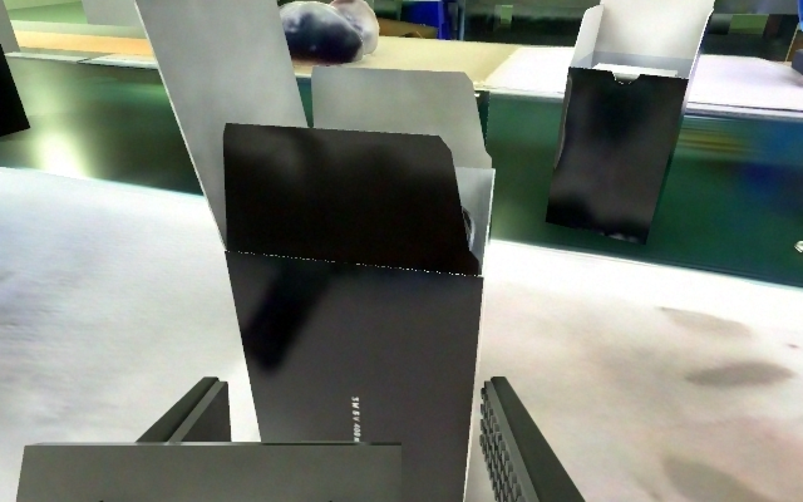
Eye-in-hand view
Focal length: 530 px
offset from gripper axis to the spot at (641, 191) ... Right: 6.9 in, up: 1.9 in
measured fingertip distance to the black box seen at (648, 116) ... 10.8 in
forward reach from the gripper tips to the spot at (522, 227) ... 9.5 in
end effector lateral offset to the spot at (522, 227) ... Right: 4.1 in
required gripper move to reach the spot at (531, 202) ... Right: 4.7 in, up: 1.3 in, forward: 11.2 in
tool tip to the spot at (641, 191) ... 10.8 in
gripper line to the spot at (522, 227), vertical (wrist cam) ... Up: 0.7 in
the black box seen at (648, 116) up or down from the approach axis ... Up
